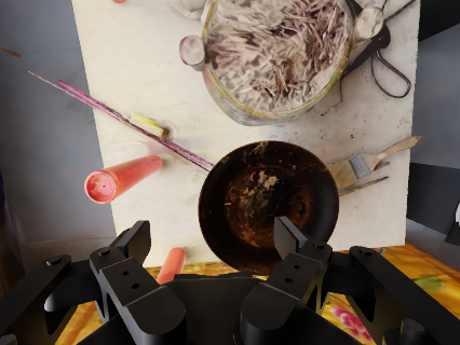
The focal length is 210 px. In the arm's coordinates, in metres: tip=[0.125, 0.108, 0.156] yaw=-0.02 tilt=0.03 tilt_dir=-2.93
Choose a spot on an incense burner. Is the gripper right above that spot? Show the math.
Incense burner: at (239, 51)
Going straight down, the gripper lands at: (215, 184)
Offset right in the picture ≈ 0.030 m
Offset up in the picture ≈ 0.158 m
Picture right, in the arm's axes = (cos(yaw), sin(yaw)) = (cos(-0.02), sin(-0.02)) = (1.000, -0.020)
Picture up, in the arm's axes = (-sin(yaw), cos(yaw)) = (0.020, 1.000)
Move = offset right × picture right + offset up × picture up = 0.030 × (1.000, -0.020) + 0.158 × (0.020, 1.000) = (0.033, 0.157) m
Goal = tip + move = (0.125, 0.108) + (0.033, 0.157) = (0.158, 0.265) m
Length of the move = √(0.033² + 0.157²) = 0.160 m
Lined up (within 0.02 m)? 0.160 ≥ 0.02, so no
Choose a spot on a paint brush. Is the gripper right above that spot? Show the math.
Paint brush: at (366, 164)
Going straight down, the gripper lands at: (215, 184)
Offset right in the picture ≈ 0.286 m
Offset up in the picture ≈ 0.007 m
Picture right, in the arm's axes = (cos(yaw), sin(yaw)) = (cos(-0.02), sin(-0.02)) = (1.000, -0.020)
Picture up, in the arm's axes = (-sin(yaw), cos(yaw)) = (0.020, 1.000)
Move = offset right × picture right + offset up × picture up = 0.286 × (1.000, -0.020) + 0.007 × (0.020, 1.000) = (0.286, 0.001) m
Goal = tip + move = (0.125, 0.108) + (0.286, 0.001) = (0.411, 0.109) m
Length of the move = √(0.286² + 0.001²) = 0.286 m
Lined up (within 0.02 m)? 0.286 ≥ 0.02, so no
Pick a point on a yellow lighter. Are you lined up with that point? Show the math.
Yellow lighter: at (158, 130)
Going straight down, the gripper lands at: (215, 184)
Offset right in the picture ≈ -0.108 m
Offset up in the picture ≈ 0.077 m
Picture right, in the arm's axes = (cos(yaw), sin(yaw)) = (cos(-0.02), sin(-0.02)) = (1.000, -0.020)
Picture up, in the arm's axes = (-sin(yaw), cos(yaw)) = (0.020, 1.000)
Move = offset right × picture right + offset up × picture up = -0.108 × (1.000, -0.020) + 0.077 × (0.020, 1.000) = (-0.106, 0.079) m
Goal = tip + move = (0.125, 0.108) + (-0.106, 0.079) = (0.019, 0.187) m
Length of the move = √((-0.106)² + 0.079²) = 0.132 m
Lined up (within 0.02 m)? 0.132 ≥ 0.02, so no
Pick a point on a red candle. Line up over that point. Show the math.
Red candle: at (139, 168)
Going straight down, the gripper lands at: (215, 184)
Offset right in the picture ≈ -0.108 m
Offset up in the picture ≈ 0.021 m
Picture right, in the arm's axes = (cos(yaw), sin(yaw)) = (cos(-0.02), sin(-0.02)) = (1.000, -0.020)
Picture up, in the arm's axes = (-sin(yaw), cos(yaw)) = (0.020, 1.000)
Move = offset right × picture right + offset up × picture up = -0.108 × (1.000, -0.020) + 0.021 × (0.020, 1.000) = (-0.108, 0.023) m
Goal = tip + move = (0.125, 0.108) + (-0.108, 0.023) = (0.017, 0.131) m
Length of the move = √((-0.108)² + 0.023²) = 0.110 m
Lined up before moving (within 0.02 m)? 0.110 ≥ 0.02, so no
